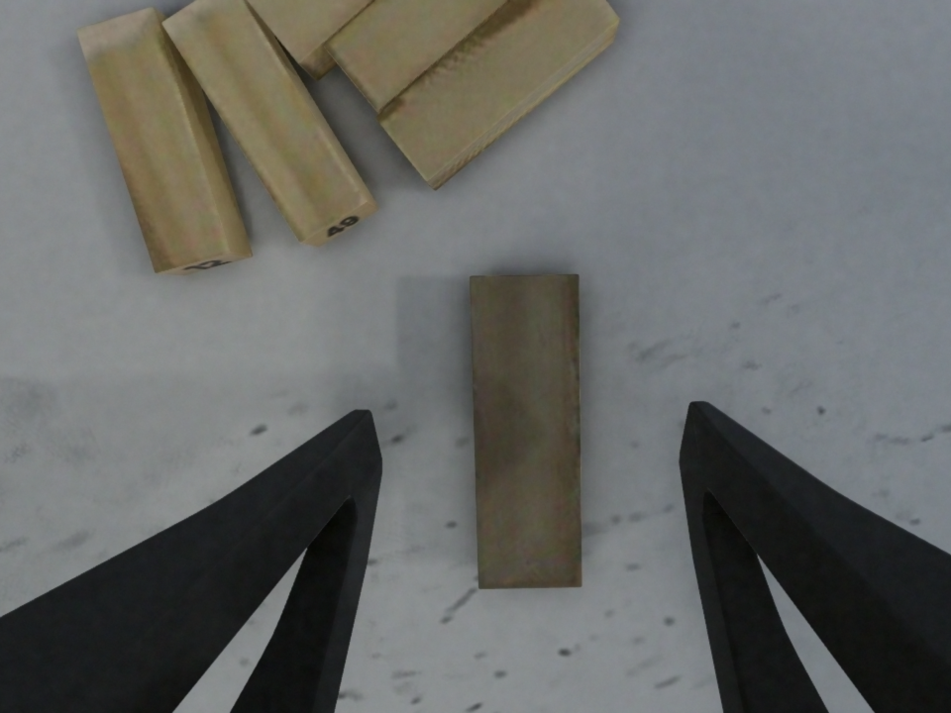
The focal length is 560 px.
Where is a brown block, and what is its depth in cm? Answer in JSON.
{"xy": [521, 388], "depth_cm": 11.6}
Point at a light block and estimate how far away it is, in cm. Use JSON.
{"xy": [313, 214], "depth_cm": 11.5}
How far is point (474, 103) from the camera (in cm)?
11.3
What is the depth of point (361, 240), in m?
0.125
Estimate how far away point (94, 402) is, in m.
0.129
